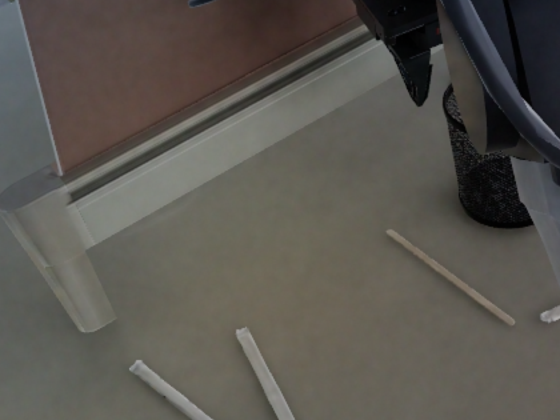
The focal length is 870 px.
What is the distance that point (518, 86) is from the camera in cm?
24.5

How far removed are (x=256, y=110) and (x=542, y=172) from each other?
43.4cm

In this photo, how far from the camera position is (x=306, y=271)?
0.697 meters

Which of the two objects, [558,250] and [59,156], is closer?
[558,250]

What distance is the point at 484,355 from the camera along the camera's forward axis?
0.596m

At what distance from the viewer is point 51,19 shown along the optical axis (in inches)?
22.37

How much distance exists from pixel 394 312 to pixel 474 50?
0.466 meters

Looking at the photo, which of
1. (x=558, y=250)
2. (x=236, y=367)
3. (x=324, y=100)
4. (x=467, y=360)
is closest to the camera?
(x=558, y=250)

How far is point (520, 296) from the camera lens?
0.627 metres

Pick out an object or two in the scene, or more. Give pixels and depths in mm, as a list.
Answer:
- wooden stirrer [511,323]: 609 mm
- wrapped stirrer [151,378]: 646 mm

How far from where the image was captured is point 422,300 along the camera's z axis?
0.646 m

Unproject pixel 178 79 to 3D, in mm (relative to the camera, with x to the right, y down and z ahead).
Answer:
(-75, -96, 640)

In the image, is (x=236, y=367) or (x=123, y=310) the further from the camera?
(x=123, y=310)

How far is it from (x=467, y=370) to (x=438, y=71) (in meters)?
0.368

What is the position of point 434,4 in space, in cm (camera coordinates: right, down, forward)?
(9.5, -12.7, 53.8)

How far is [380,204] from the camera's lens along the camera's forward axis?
735mm

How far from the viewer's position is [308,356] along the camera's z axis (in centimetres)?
63.1

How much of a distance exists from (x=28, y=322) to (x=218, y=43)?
28.5cm
